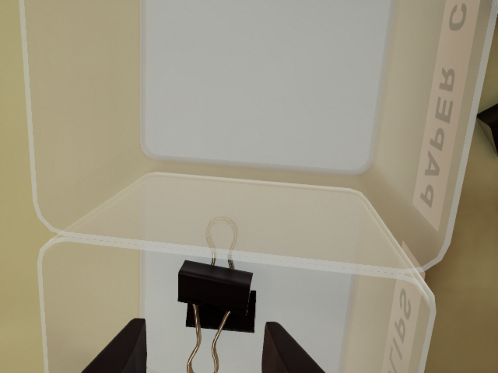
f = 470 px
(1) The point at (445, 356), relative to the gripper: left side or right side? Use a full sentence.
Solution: To grasp the point at (445, 356), the jaws have to slide right.
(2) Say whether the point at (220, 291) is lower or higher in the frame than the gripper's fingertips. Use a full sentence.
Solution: The point at (220, 291) is higher in the frame.
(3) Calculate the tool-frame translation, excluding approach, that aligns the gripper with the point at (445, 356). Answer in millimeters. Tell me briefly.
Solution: Move 70 mm right and 21 mm down.
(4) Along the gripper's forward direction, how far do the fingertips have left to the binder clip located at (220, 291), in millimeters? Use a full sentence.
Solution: In the pointing direction, the distance still to close between the jaws and the binder clip located at (220, 291) is 19 mm.
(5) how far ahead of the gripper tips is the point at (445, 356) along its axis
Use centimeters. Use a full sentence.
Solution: The forward offset of the point at (445, 356) from the gripper's fingertips along the tool axis is 1.7 cm.
